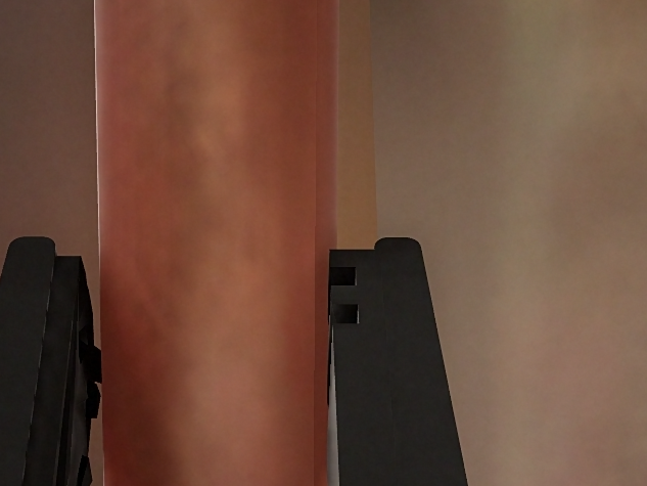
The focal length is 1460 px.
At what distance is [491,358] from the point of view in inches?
5.23

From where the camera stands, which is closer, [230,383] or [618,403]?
[230,383]

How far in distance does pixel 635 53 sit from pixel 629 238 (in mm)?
16

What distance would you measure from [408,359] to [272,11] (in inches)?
1.10

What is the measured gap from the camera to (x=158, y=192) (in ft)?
0.364

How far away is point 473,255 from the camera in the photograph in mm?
131

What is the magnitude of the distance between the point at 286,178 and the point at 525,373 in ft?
0.112

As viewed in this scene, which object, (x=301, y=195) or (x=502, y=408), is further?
(x=502, y=408)

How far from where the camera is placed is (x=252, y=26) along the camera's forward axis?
10.9cm

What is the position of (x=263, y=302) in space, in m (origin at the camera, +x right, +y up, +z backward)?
(-0.005, -0.005, -0.112)

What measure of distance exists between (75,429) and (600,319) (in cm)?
5.0

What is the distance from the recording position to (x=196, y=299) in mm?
111

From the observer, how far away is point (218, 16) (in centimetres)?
10.8

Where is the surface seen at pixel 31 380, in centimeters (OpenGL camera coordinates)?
(-2.1, -1.0, -10.6)

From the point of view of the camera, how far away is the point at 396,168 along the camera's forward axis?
0.428ft

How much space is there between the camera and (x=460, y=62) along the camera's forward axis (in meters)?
0.129

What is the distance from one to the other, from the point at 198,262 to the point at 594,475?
4.6 centimetres

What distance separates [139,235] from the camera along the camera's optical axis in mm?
112

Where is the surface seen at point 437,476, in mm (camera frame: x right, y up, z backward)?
(8, -16, -101)
